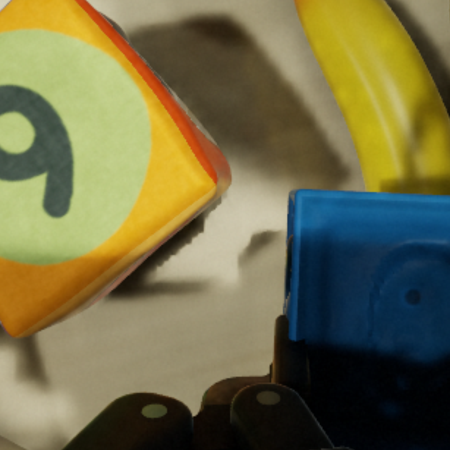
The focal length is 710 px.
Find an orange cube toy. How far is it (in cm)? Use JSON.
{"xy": [69, 122], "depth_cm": 20.0}
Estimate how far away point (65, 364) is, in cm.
28.2
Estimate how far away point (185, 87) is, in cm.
27.7
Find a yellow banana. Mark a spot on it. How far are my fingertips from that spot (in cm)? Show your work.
Where the fingertips would meet: pixel (402, 355), depth ≈ 16.6 cm
Yellow banana: pixel (395, 144), depth ≈ 24.2 cm
Forward = object depth - fingertip depth = 24.2 - 16.6 = 7.6 cm
Right of the fingertips ≈ 1.2 cm
Down from the fingertips ≈ -5.6 cm
Straight-line distance = sqrt(forward^2 + right^2 + down^2) = sqrt(7.6^2 + 1.2^2 + (-5.6)^2) = 9.5 cm
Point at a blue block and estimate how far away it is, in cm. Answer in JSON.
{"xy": [408, 355], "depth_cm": 14.7}
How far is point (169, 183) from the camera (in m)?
0.198
